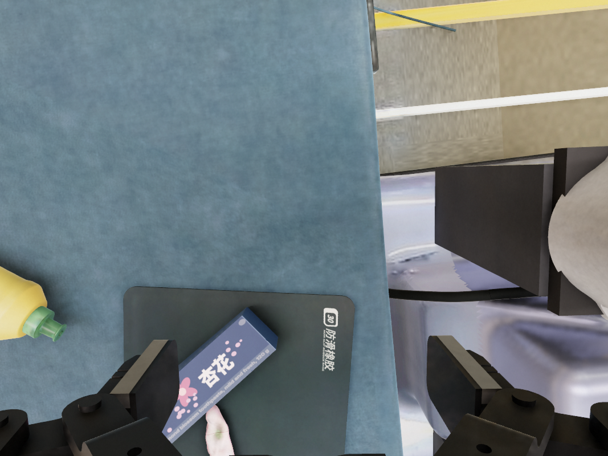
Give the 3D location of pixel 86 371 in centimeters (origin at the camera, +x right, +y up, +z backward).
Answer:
(-24.2, -15.9, -45.4)

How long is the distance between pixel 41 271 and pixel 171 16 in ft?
0.98

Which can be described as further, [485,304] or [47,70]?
[485,304]

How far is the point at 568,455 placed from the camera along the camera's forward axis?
0.09 metres

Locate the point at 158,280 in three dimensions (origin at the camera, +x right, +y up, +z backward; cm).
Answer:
(-15.7, -5.6, -44.3)

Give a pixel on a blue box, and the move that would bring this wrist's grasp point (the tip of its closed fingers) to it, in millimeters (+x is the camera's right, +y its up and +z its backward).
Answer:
(213, 358), offset (-90, -84, -264)

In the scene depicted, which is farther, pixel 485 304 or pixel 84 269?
pixel 485 304

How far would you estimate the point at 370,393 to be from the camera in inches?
18.37

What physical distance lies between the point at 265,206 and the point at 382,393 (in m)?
0.24

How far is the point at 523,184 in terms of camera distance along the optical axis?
0.48 metres

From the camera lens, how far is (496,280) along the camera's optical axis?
0.70m

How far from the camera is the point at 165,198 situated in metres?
0.43

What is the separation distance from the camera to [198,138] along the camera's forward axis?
424 mm

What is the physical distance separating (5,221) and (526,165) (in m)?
0.57

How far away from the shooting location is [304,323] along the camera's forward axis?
451 millimetres

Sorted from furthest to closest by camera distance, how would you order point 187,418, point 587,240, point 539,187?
point 539,187 > point 187,418 > point 587,240

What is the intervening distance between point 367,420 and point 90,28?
506 millimetres

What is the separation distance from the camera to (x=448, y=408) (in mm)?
124
